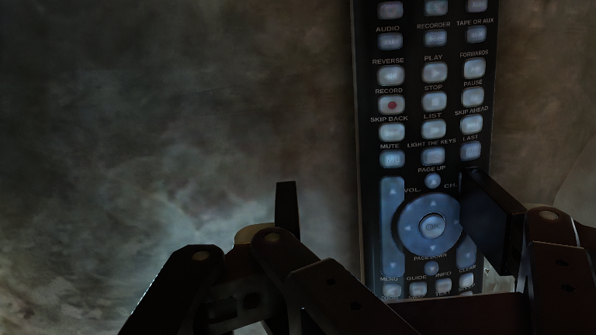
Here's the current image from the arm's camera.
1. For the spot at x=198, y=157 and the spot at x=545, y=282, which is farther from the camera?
The spot at x=198, y=157
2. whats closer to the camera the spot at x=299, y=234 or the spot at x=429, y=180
The spot at x=299, y=234
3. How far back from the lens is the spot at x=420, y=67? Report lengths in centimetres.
15.2 cm
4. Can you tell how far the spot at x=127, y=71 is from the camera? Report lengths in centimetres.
16.8 cm
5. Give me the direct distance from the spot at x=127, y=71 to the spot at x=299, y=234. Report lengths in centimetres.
9.0 cm
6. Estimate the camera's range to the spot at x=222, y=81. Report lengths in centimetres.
17.1 cm
